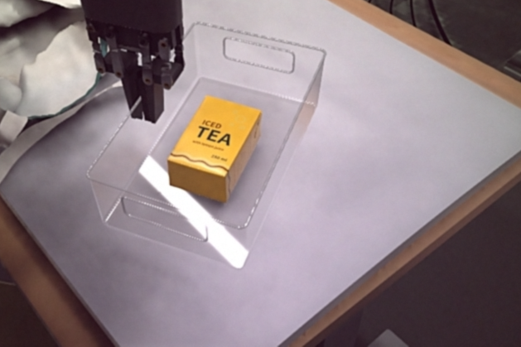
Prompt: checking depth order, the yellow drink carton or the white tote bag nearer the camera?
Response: Looks like the yellow drink carton.

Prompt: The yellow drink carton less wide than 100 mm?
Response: Yes

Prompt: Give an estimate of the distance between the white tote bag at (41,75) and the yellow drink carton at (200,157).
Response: It's about 246 mm.

